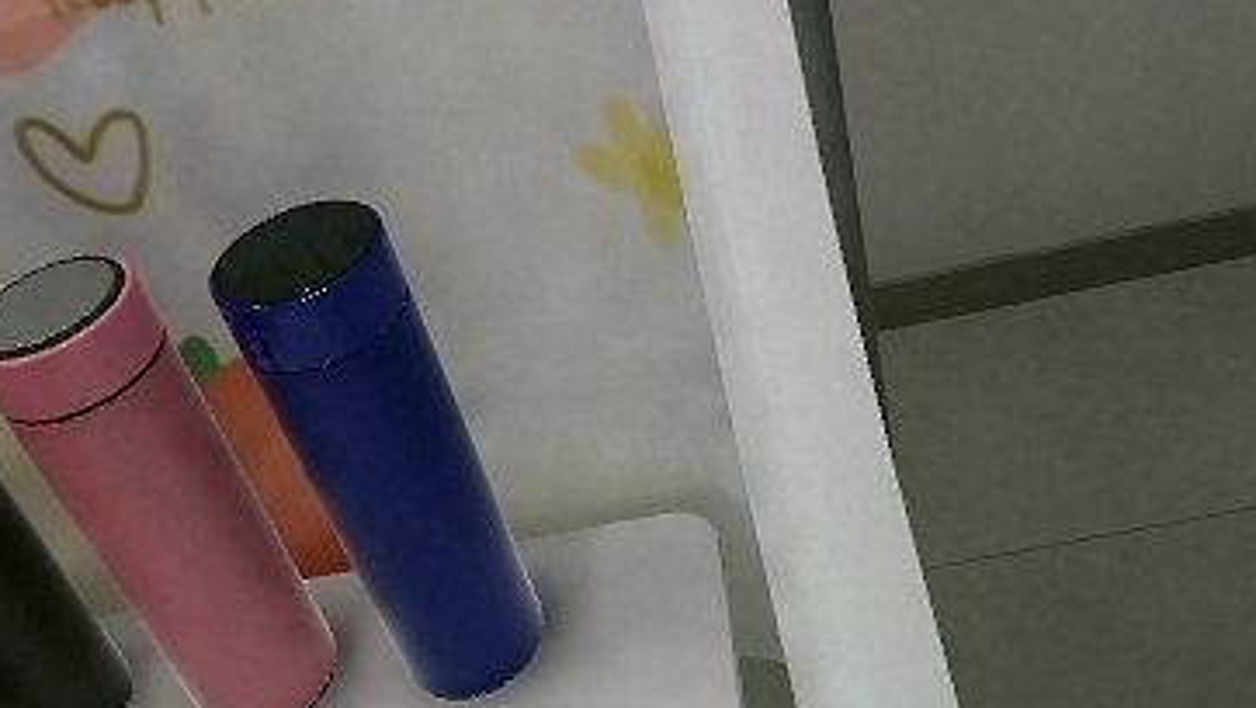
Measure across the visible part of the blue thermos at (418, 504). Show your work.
Physical size ≈ 6.2 cm
Edge pixels: (338, 537), (488, 476)
Size in pixels = √((488 − 338)² + (537 − 476)²) = 162 px
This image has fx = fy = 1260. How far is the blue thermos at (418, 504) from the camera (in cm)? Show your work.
Distance = focal length × physical size / size in pixels = 1260 × 6.2 / 162 = 48.2 cm
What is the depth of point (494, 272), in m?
0.560
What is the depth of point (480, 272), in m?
0.560
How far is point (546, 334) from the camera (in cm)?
57.7
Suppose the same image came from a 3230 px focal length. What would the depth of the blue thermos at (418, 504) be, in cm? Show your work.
Distance = focal length × physical size / size in pixels = 3230 × 6.2 / 162 = 123.6 cm
